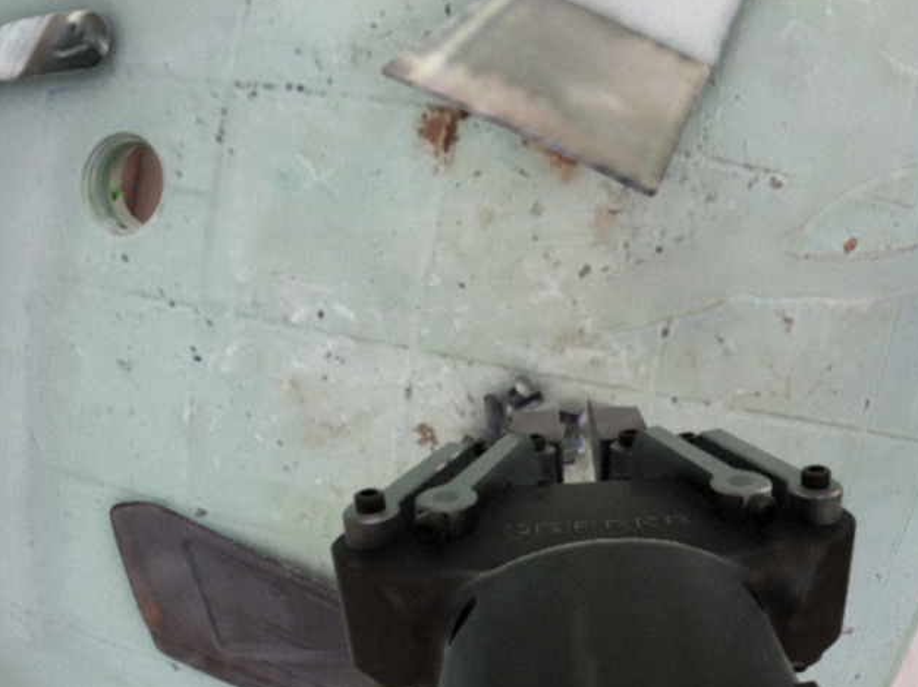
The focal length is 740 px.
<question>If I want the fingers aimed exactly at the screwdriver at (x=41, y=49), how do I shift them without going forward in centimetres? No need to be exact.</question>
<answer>Needs 22 centimetres to the left and 14 centimetres up to point at the screwdriver at (x=41, y=49).</answer>
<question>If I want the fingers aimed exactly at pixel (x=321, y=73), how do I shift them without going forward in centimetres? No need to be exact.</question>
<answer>Needs 10 centimetres to the left and 12 centimetres up to point at pixel (x=321, y=73).</answer>
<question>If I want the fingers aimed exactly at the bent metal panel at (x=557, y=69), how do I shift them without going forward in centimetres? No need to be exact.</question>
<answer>Needs 0 centimetres to the left and 11 centimetres up to point at the bent metal panel at (x=557, y=69).</answer>
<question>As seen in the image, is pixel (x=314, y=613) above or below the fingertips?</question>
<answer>In the image, pixel (x=314, y=613) is below the fingertips.</answer>
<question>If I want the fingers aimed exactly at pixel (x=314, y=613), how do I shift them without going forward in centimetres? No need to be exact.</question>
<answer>Needs 11 centimetres to the left and 12 centimetres down to point at pixel (x=314, y=613).</answer>
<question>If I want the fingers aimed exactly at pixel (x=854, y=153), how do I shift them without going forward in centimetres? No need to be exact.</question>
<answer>Needs 12 centimetres to the right and 9 centimetres up to point at pixel (x=854, y=153).</answer>
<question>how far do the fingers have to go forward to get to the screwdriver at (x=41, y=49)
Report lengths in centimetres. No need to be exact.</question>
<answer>Close to 4 centimetres.</answer>
